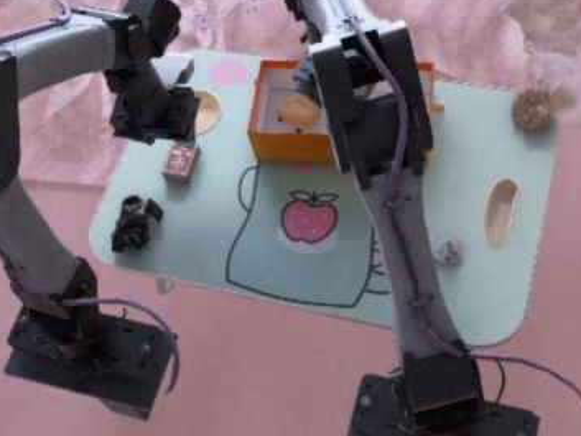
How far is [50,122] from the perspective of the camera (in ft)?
5.06

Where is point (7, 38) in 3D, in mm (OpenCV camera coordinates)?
(-266, -169, 789)

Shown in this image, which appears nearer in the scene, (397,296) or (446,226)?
(397,296)

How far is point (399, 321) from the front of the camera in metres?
0.83

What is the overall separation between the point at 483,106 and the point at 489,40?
26.4 centimetres

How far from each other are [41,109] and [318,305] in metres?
0.74

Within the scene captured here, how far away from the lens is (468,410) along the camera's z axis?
880 mm

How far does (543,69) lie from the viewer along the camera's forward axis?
142.7 cm

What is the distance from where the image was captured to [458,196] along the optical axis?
1.14 m

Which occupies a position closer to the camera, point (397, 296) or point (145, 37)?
point (397, 296)

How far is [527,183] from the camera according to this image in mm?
1131

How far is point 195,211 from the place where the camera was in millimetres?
1189

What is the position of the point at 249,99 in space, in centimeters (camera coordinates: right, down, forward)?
(-6.2, -17.9, 127.2)

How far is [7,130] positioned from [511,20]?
0.96 m

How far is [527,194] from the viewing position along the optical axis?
112.2cm

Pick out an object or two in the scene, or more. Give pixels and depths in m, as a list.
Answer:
- fuzzy brown ball (537, 112): 1.150 m

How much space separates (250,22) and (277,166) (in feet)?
1.27

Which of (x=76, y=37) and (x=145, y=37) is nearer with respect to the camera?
(x=76, y=37)
